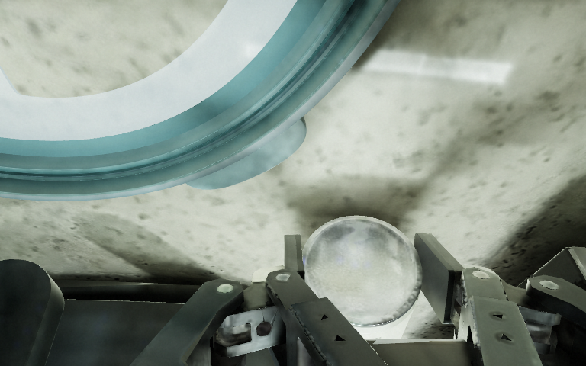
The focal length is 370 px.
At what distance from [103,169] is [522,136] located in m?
0.164

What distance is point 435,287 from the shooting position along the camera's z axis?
14.1 centimetres

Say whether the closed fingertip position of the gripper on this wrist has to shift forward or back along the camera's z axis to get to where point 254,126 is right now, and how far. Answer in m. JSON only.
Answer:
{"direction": "back", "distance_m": 0.045}

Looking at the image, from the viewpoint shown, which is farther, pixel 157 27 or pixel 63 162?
pixel 63 162

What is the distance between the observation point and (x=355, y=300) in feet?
0.504

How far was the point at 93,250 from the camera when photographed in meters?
0.207

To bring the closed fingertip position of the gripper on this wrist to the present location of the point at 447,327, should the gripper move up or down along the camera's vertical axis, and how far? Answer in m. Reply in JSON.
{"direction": "down", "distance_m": 0.081}

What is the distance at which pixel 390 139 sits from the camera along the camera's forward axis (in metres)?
0.145

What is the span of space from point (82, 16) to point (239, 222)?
11.0 centimetres

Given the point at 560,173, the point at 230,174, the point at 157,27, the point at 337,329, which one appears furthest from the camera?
the point at 560,173

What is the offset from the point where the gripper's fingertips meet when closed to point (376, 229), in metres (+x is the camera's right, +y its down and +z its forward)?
(0.010, -0.010, 0.002)

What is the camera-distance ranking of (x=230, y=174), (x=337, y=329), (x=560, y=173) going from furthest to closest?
(x=560, y=173), (x=230, y=174), (x=337, y=329)

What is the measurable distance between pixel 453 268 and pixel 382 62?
0.076 meters

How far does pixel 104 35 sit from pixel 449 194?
0.495 ft

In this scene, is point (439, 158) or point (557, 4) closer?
point (557, 4)

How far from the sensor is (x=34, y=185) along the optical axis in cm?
14.6

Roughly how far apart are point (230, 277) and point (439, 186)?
135 mm

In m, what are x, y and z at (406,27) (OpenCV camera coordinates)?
(0.035, -0.047, 0.112)

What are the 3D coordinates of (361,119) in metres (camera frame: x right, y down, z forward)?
(0.026, -0.024, 0.138)

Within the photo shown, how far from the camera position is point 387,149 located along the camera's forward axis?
0.150m

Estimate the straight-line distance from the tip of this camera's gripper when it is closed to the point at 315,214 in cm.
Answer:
2.7

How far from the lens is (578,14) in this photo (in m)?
0.109

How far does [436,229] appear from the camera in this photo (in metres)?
0.191

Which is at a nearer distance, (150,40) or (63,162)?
(150,40)

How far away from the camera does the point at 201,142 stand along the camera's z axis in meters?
0.133

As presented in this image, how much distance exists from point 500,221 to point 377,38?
4.85 inches

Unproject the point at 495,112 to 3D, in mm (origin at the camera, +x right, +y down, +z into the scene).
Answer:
(75, -26, 136)
